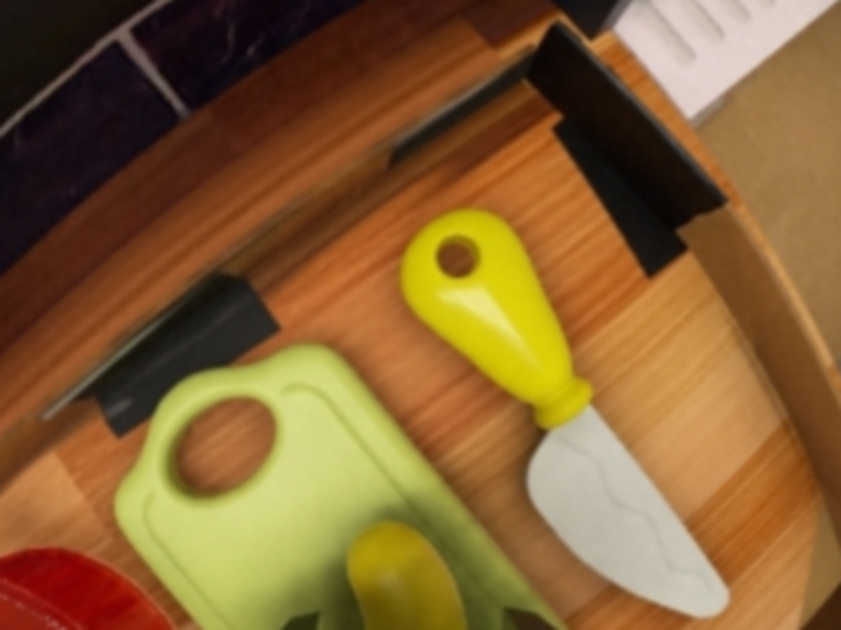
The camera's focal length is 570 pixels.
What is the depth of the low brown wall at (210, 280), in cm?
14.0
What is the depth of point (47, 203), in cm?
13.8
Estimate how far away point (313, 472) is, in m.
0.14
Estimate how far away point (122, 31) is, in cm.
10.4
